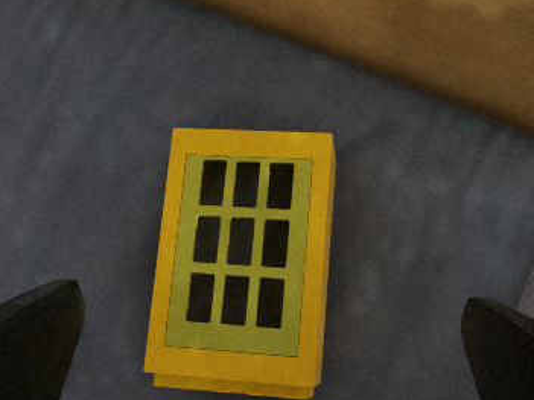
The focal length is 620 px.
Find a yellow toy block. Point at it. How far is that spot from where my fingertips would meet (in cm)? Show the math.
Where the fingertips would meet: pixel (279, 285), depth: about 14.0 cm
Yellow toy block: pixel (271, 376), depth: about 22.1 cm
Forward = object depth - fingertip depth = 22.1 - 14.0 = 8.1 cm
Right of the fingertips: about -0.4 cm
Down from the fingertips: about 3.8 cm
Distance = sqrt(forward^2 + right^2 + down^2) = sqrt(8.1^2 + (-0.4)^2 + 3.8^2) = 9.0 cm
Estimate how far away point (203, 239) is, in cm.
27.3
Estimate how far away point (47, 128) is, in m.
0.29
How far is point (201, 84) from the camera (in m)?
0.28
